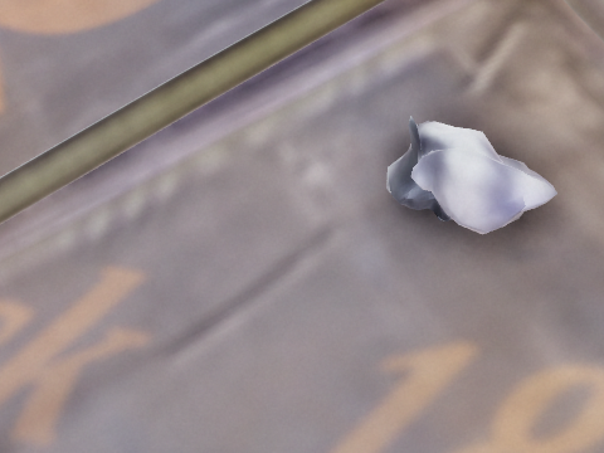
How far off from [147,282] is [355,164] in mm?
47

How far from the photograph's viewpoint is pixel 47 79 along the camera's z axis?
25.2 centimetres

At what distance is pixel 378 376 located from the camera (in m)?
0.20

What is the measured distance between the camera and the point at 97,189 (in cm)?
23.3

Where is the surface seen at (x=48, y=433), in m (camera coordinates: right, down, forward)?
(-0.045, 0.037, 0.203)

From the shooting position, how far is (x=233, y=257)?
0.22m

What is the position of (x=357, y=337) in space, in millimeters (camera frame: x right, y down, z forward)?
(10, 20, 205)

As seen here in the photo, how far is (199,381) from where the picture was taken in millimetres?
205

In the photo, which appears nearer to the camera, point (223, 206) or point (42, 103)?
point (223, 206)

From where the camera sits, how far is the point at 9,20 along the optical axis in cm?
26.4

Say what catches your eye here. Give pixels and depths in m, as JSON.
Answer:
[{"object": "small crumpled scrap", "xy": [448, 162], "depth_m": 0.198}]

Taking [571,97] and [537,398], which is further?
[571,97]

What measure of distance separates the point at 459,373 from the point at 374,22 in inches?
3.45

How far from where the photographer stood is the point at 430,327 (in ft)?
0.67

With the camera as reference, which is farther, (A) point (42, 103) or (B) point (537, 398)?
(A) point (42, 103)

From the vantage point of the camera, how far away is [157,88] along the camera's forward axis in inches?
9.07

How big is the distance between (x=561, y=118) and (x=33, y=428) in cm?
11.8

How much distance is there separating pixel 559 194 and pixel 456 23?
50 mm
